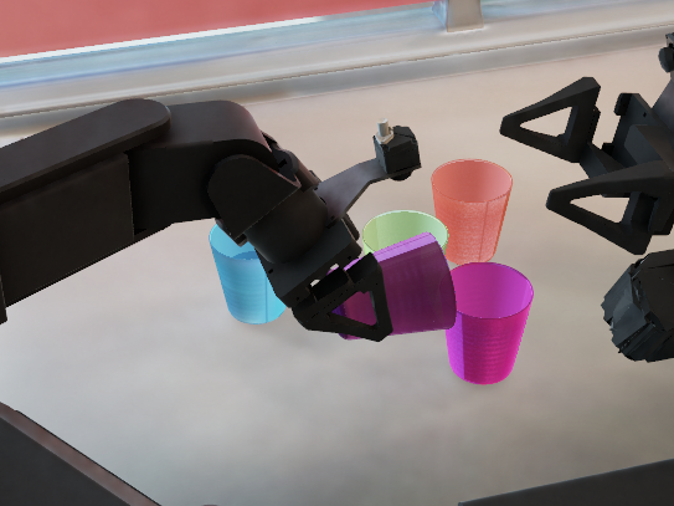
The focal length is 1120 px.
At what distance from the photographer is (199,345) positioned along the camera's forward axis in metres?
0.98

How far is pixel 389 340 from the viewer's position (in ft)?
3.23

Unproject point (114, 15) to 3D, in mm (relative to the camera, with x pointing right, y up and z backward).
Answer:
(-258, 276, -1289)

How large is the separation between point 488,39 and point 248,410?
674 millimetres

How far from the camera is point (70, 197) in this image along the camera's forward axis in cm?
64.4

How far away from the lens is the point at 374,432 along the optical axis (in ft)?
2.94

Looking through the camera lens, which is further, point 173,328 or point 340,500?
point 173,328

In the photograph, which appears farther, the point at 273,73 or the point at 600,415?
the point at 273,73

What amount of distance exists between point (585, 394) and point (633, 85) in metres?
0.56

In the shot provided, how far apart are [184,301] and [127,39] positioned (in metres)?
0.42

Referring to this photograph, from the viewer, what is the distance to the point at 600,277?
1051 millimetres

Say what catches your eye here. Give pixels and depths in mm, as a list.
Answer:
- magenta plastic cup (483, 302): 952 mm

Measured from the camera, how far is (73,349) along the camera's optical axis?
982 mm

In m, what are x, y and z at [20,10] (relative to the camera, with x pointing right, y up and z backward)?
(-0.360, 0.275, -1.257)

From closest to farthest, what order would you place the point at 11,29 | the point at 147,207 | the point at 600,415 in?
the point at 147,207, the point at 600,415, the point at 11,29

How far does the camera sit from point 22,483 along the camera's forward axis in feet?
1.38

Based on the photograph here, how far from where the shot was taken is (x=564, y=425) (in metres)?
0.90

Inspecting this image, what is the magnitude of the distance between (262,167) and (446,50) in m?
0.73
